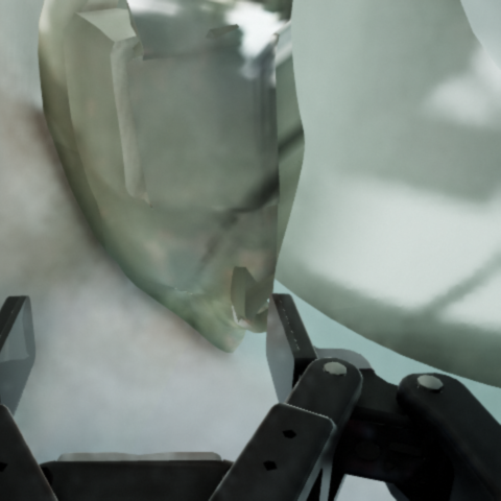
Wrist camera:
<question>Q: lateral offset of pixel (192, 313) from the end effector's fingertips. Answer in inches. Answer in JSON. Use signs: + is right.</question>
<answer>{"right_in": 0.6}</answer>
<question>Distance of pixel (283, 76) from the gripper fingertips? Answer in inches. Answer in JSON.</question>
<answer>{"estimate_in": 3.1}</answer>
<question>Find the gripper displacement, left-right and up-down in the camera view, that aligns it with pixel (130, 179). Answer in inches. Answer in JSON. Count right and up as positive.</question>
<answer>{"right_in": -0.3, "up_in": 1.5}</answer>
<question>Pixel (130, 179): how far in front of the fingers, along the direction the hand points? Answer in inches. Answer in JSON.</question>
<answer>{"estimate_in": 0.8}</answer>
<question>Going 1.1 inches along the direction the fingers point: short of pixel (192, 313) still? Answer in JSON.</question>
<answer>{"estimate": true}</answer>
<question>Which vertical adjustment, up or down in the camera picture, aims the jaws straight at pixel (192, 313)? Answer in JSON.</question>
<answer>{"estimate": "down"}</answer>
